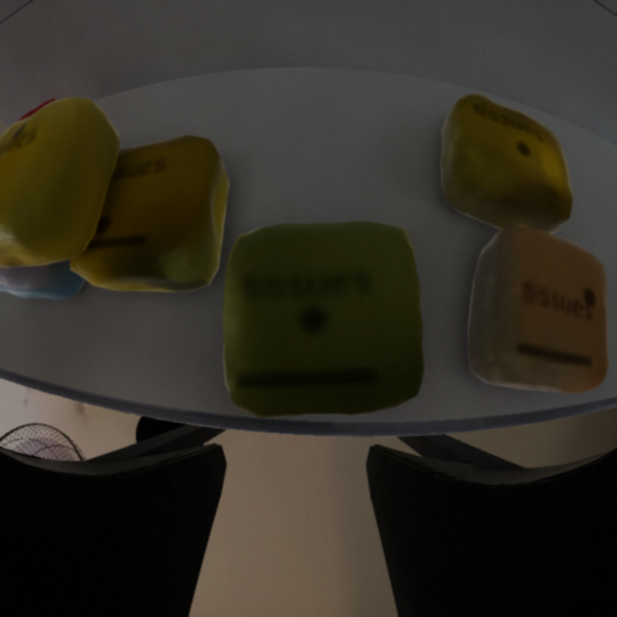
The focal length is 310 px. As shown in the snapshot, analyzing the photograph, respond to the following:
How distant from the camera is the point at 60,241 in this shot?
130 mm

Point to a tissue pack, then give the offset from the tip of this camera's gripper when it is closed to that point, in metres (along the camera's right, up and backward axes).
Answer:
[320,334], offset (0.011, 0.032, -0.051)

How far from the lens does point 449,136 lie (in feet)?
0.665

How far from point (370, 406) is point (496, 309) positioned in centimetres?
9.5

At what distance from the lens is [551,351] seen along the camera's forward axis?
142mm

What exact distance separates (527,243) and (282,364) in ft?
0.535

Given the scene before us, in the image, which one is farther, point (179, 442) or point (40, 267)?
point (179, 442)

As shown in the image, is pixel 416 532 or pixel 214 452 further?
pixel 214 452

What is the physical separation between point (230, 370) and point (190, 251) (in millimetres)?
71

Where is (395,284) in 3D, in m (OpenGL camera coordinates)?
(0.043, 0.012, -0.151)

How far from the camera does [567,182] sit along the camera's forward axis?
16.9 cm

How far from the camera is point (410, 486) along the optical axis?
58 mm

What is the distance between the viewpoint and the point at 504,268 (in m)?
0.162

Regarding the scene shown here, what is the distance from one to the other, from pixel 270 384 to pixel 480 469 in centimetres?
11.0

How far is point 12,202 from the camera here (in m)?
0.101

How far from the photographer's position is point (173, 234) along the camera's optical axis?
161mm

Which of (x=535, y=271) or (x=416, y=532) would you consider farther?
(x=535, y=271)

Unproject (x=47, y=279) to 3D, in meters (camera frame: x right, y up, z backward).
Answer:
(-0.188, 0.021, -0.170)

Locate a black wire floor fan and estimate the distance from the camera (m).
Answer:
(46,444), 0.436 m
